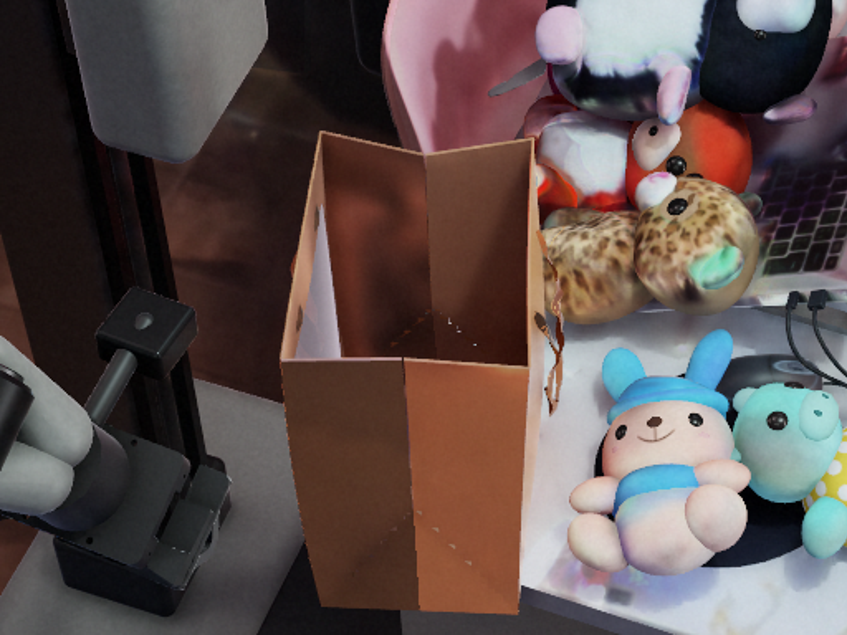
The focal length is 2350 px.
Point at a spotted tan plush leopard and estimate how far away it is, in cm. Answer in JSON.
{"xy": [607, 270], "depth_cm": 188.9}
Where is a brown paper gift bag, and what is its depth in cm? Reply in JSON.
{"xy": [369, 420], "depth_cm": 161.5}
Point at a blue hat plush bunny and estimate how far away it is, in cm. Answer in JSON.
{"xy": [659, 427], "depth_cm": 177.5}
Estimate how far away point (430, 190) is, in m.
1.716
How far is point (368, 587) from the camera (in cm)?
176.6
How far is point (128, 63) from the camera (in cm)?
178.4
